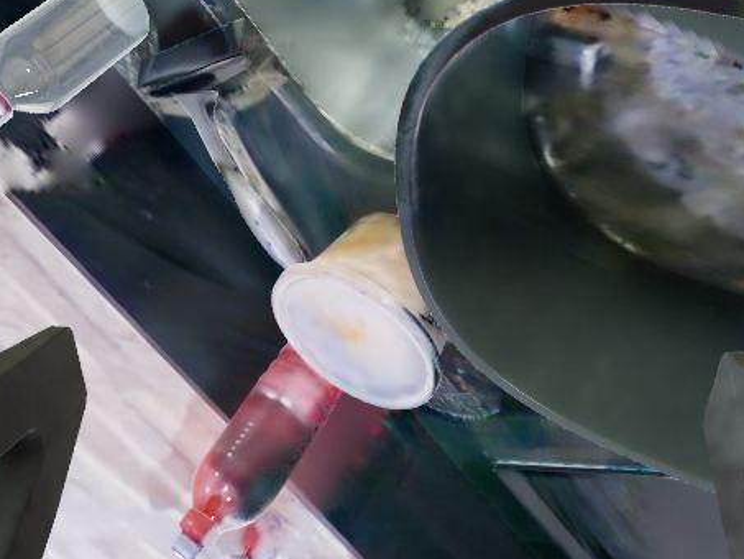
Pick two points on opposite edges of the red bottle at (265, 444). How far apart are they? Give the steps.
Physical span ≈ 5.5 cm
Edge pixels: (230, 419), (296, 466)
Span in pixels = √((296 - 230)² + (466 - 419)²) = 81 px
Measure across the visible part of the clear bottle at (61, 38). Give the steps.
Physical span ≈ 5.1 cm
Edge pixels: (37, 8), (93, 78)
Span in pixels = √((93 - 37)² + (78 - 8)²) = 90 px
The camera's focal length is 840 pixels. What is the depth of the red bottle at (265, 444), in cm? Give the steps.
Depth = focal length · physical span / span in pixels = 840 · 5.5 / 81 = 57.0 cm
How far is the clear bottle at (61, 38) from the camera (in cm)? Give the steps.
Depth = focal length · physical span / span in pixels = 840 · 5.1 / 90 = 47.6 cm
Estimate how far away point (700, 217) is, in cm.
39.1
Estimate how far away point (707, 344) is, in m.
0.393
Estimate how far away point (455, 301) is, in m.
0.376
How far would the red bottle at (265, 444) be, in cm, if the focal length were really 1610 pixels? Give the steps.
Depth = focal length · physical span / span in pixels = 1610 · 5.5 / 81 = 109.3 cm
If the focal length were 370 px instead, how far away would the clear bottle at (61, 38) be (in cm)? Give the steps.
Depth = focal length · physical span / span in pixels = 370 · 5.1 / 90 = 21.0 cm
